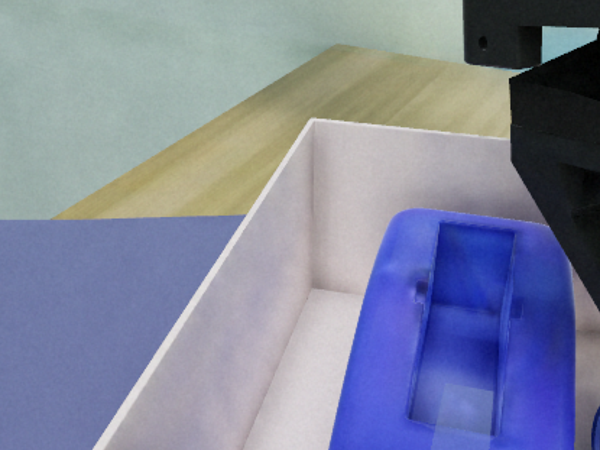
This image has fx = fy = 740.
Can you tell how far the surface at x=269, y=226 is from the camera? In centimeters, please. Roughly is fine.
Roughly 20 cm

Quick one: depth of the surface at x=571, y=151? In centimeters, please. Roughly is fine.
Roughly 14 cm

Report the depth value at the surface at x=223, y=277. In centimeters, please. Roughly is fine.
Roughly 17 cm

